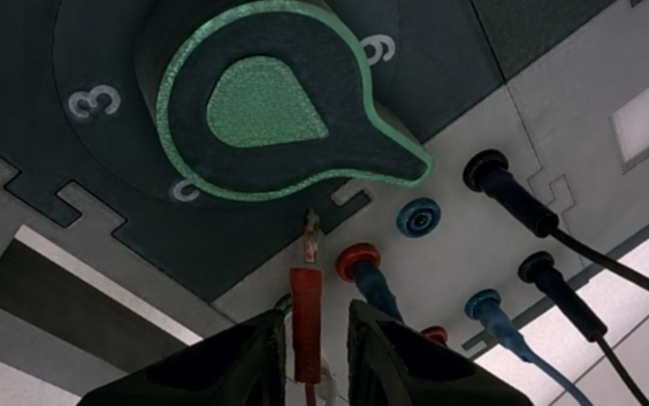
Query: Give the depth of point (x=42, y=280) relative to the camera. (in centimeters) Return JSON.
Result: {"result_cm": 16.3}
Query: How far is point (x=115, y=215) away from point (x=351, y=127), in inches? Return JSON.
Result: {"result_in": 2.3}
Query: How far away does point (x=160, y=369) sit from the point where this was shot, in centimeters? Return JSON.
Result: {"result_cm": 10.3}
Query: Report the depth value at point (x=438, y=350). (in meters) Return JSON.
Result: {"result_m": 0.110}
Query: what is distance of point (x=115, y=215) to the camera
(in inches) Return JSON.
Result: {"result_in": 5.4}
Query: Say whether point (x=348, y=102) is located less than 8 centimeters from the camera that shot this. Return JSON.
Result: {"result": false}
